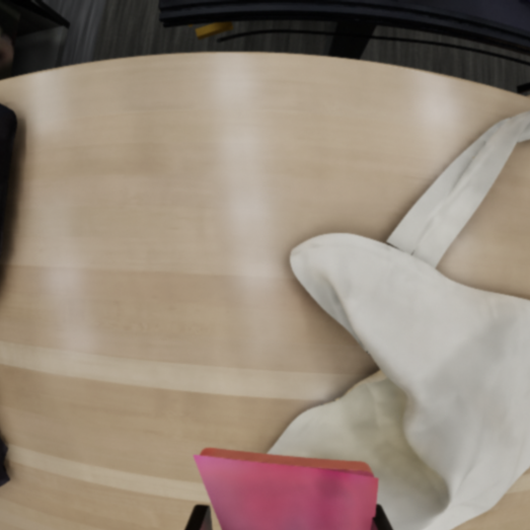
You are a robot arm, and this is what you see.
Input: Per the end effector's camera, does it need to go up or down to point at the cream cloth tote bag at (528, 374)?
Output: Up.
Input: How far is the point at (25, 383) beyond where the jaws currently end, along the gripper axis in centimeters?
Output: 17.7 cm.
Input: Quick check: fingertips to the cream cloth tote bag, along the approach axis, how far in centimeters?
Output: 13.5 cm.
